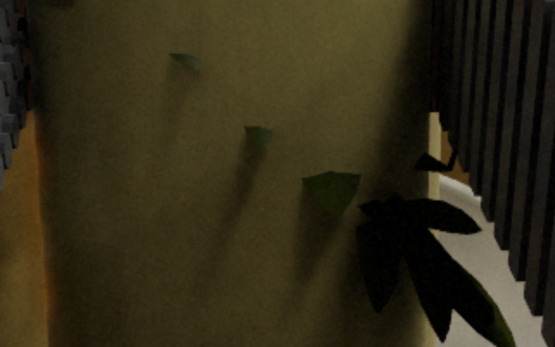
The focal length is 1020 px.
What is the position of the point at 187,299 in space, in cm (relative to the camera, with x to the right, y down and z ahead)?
(-0.8, 1.1, 9.0)

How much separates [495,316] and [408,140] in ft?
0.06

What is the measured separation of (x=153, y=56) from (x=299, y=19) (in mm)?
13

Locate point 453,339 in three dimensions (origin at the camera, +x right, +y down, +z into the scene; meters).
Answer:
(0.058, 0.055, 0.350)

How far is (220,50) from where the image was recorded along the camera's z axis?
0.275 ft

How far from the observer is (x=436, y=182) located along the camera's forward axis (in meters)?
0.19

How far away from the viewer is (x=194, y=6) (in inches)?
3.26

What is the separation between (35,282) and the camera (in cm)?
17.6

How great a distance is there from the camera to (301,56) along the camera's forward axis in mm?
85

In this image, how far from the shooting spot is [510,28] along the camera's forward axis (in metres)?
0.07

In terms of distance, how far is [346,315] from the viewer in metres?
0.09

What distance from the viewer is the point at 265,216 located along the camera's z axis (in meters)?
0.09

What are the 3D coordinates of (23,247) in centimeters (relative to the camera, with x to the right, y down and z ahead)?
(-4.3, 1.3, 17.2)

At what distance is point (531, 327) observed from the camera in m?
0.35

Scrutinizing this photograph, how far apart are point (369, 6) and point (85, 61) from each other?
25 millimetres
